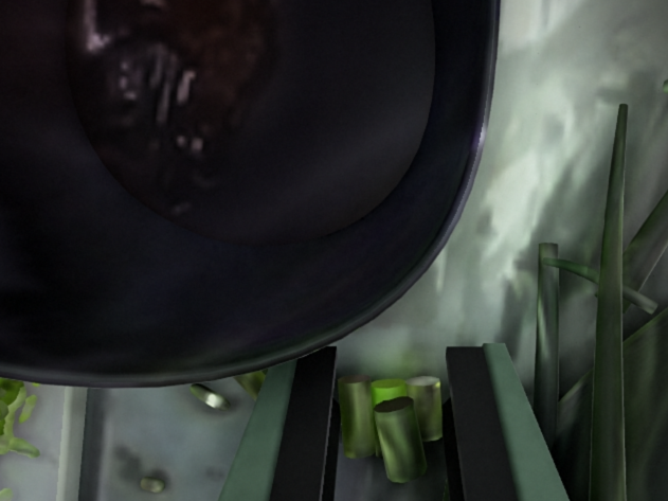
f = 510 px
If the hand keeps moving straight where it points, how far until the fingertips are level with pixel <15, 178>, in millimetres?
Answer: approximately 10 mm
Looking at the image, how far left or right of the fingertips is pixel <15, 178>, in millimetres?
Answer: left 68 mm
